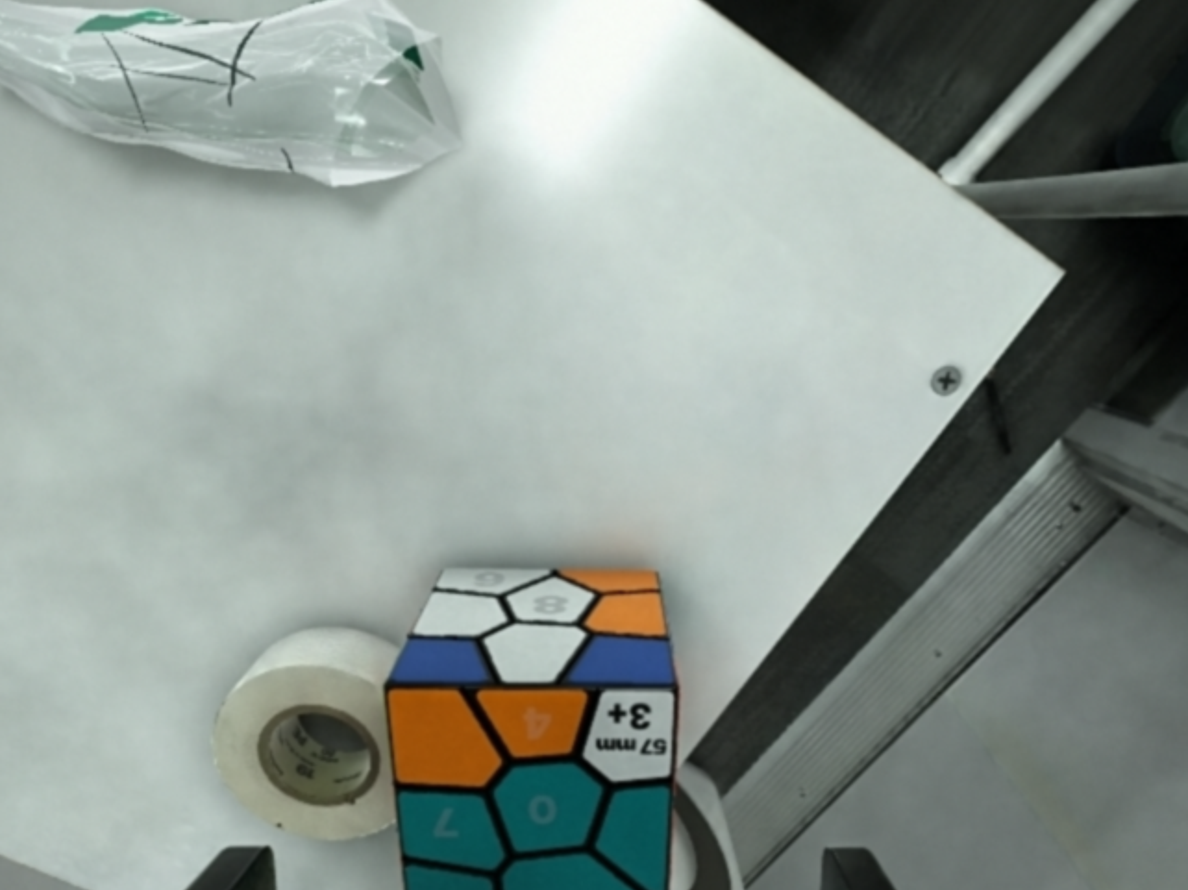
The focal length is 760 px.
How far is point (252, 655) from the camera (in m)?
0.209
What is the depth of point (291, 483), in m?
0.192
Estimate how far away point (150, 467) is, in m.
0.190
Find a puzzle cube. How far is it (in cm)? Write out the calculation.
Position in the image: (559, 796)
Edge pixels: (388, 739), (677, 742)
Span in pixels = sqrt((677 - 388)^2 + (742 - 739)^2) = 289 px
Physical span: about 5.7 cm
Depth = focal length * physical span / span in pixels = 760 * 5.7 / 289 = 15.0 cm
